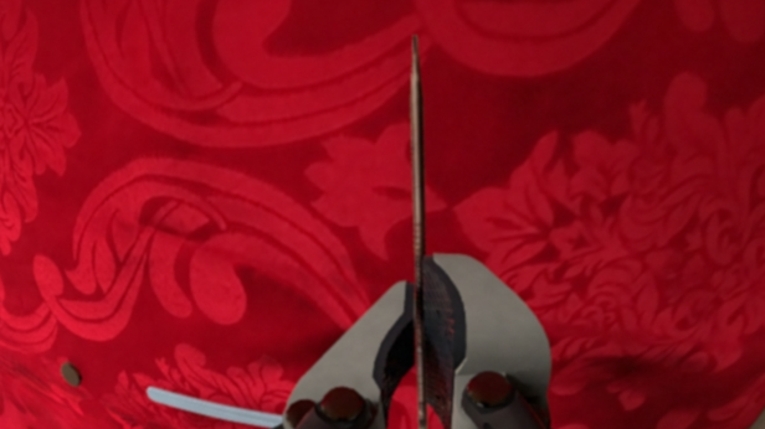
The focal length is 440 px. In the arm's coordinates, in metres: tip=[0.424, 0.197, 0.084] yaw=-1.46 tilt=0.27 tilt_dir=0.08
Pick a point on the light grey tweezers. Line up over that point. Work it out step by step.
Light grey tweezers: at (276, 419)
Going straight down, the gripper lands at: (422, 228)
Gap right in the picture ≈ -0.078 m
Gap up in the picture ≈ -0.107 m
Picture right, in the arm's axes = (cos(yaw), sin(yaw)) = (cos(-1.46), sin(-1.46)) = (0.111, -0.994)
Picture up, in the arm's axes = (-sin(yaw), cos(yaw)) = (0.994, 0.111)
Move = gap right * picture right + gap up * picture up = -0.078 * (0.111, -0.994) + (-0.107) * (0.994, 0.111) = (-0.115, 0.066) m
Goal = tip + move = (0.424, 0.197) + (-0.115, 0.066) = (0.309, 0.263) m
Length of the move = sqrt((-0.115)^2 + 0.066^2) = 0.133 m
Lined up already (within 0.02 m)? 0.133 >= 0.02, so no
